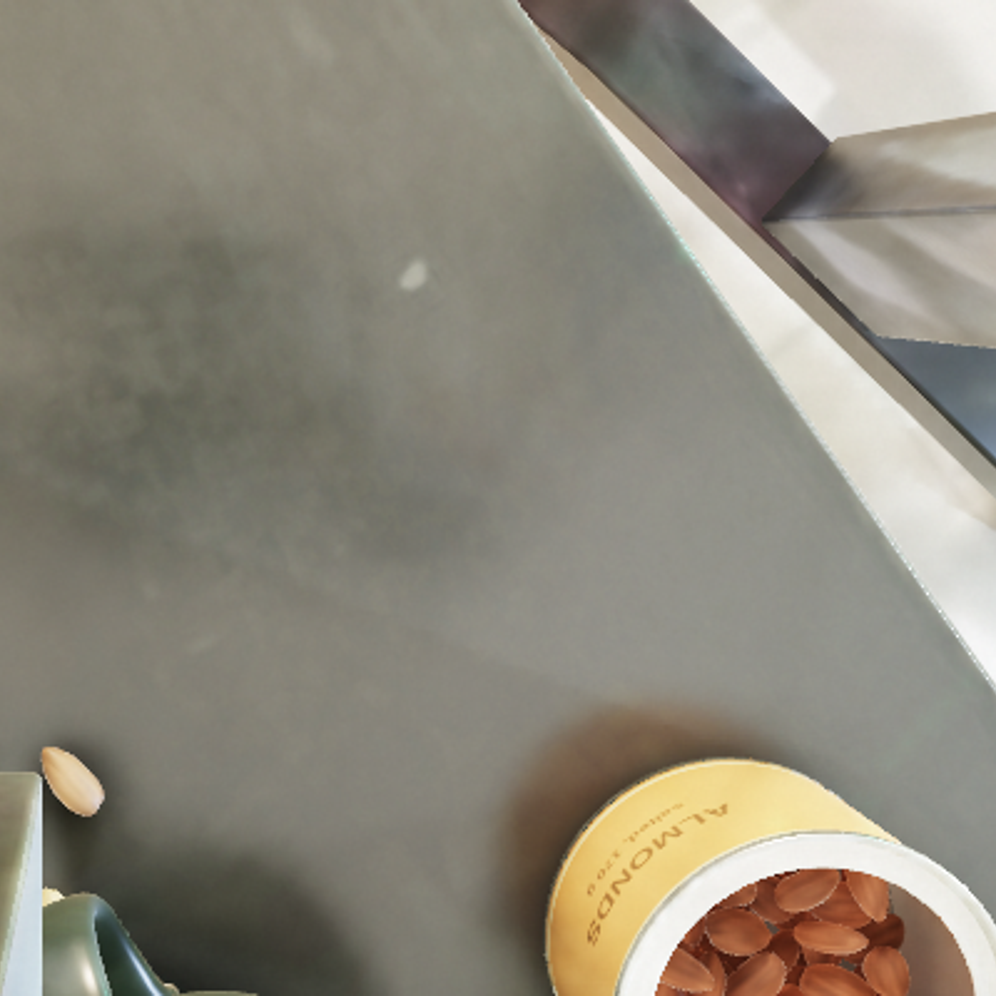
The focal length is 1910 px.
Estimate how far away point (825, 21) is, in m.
1.170
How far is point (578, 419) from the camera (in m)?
0.438
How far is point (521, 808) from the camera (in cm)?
44.8
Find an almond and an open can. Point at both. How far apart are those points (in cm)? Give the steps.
Almond: at (70, 785), depth ≈ 43.5 cm
Open can: at (643, 897), depth ≈ 40.0 cm
Offset across the image ≈ 12.4 cm
Depth offset = 43.5 - 40.0 = 3.5 cm
Straight-line distance = √(offset across the image² + depth offset²) = √(12.4² + 3.5²) = 12.9 cm
